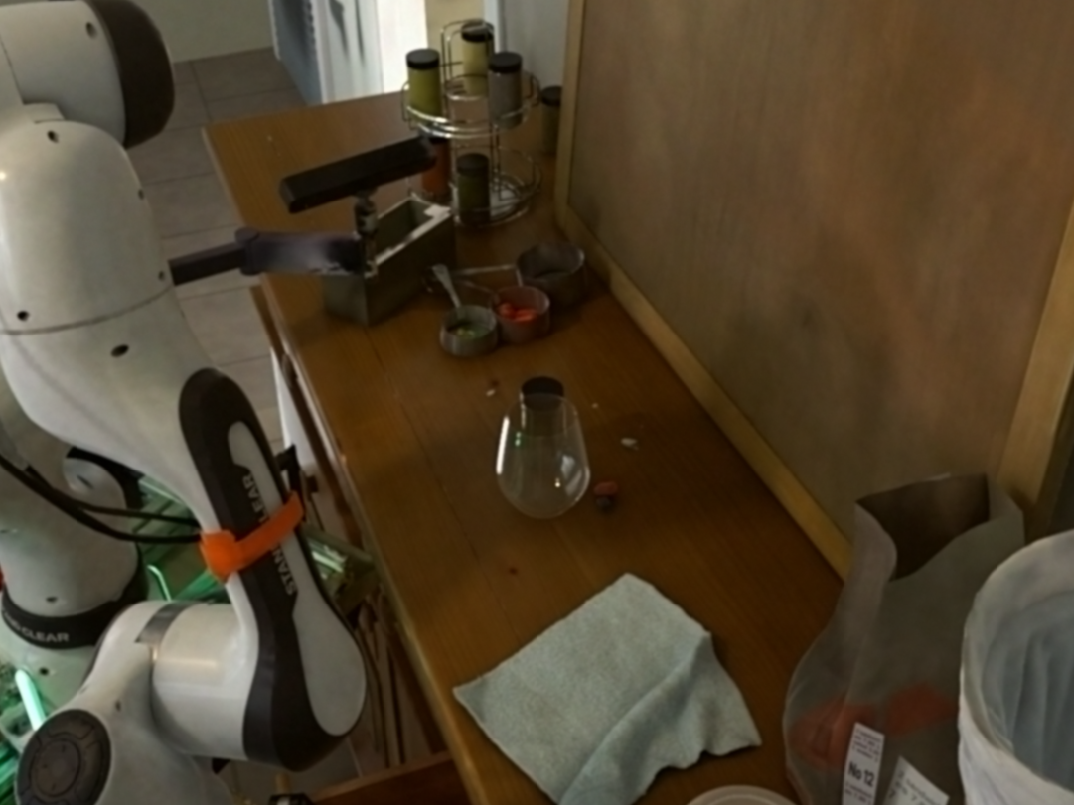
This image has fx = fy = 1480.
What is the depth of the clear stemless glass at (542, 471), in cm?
142.0
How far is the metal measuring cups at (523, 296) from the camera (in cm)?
180.9
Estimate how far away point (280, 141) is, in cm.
214.5
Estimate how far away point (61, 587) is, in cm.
122.4
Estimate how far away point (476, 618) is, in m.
1.341
